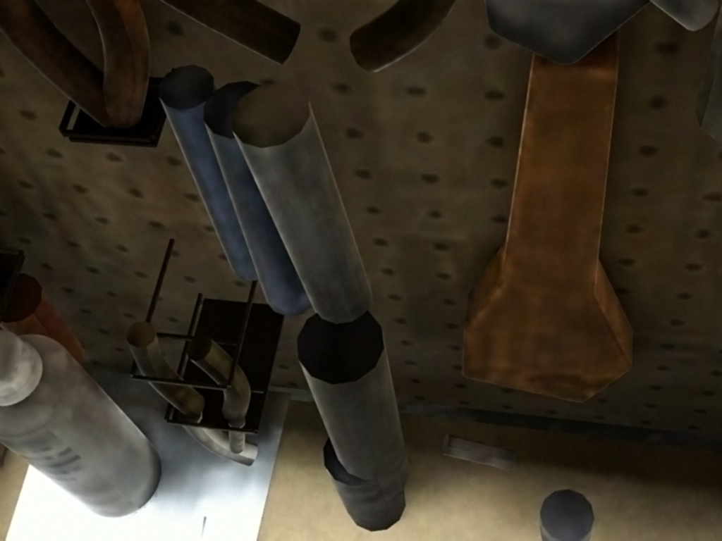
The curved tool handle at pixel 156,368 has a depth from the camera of 41.1 centimeters.
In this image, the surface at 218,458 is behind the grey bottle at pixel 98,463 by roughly 7.8 centimeters.
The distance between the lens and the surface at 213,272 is 46.1 centimeters.
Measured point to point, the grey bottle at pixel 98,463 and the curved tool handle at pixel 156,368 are 10.5 centimeters apart.
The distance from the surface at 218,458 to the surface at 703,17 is 43.5 centimeters.
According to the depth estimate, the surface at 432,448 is 55.4 centimeters from the camera.
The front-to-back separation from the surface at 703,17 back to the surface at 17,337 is 23.1 centimeters.
